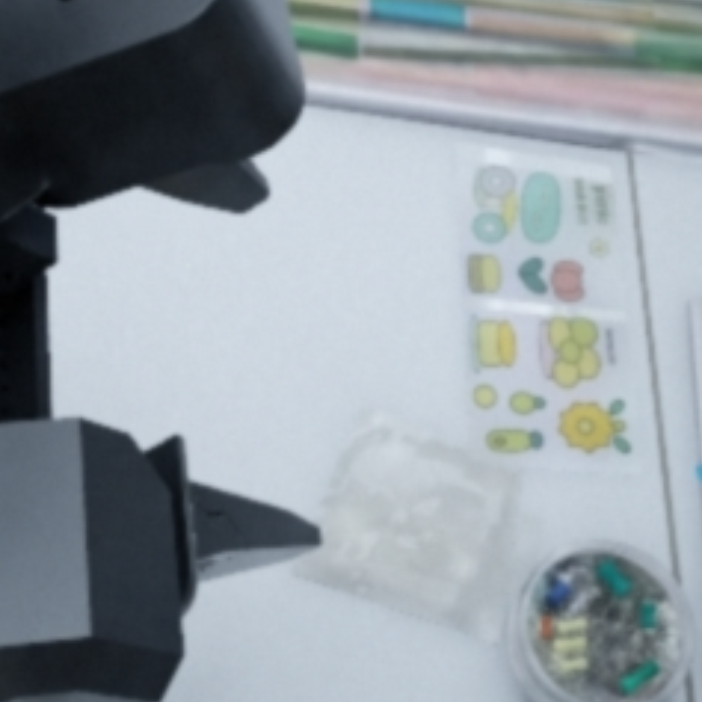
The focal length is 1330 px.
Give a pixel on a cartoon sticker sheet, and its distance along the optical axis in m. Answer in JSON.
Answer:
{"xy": [519, 273], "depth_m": 0.552}

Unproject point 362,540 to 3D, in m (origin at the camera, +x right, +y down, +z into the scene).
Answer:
(0.004, 0.070, 0.501)

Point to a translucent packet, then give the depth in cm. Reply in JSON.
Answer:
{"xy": [407, 537], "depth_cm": 50.2}

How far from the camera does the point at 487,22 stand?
1.933 feet

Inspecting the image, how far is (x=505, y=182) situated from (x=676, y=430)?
0.418ft

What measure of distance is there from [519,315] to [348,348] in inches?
2.82

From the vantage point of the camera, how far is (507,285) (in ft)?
1.804

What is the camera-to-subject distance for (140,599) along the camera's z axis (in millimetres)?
192

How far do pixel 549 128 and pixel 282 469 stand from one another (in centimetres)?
19.1

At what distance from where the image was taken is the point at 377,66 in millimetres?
582

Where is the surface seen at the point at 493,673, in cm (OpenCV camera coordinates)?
(5.1, 11.7, 49.1)

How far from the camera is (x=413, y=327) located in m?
0.543

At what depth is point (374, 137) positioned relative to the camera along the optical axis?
0.578 meters

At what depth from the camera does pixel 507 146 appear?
57.9 cm

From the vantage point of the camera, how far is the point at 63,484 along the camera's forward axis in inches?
7.56
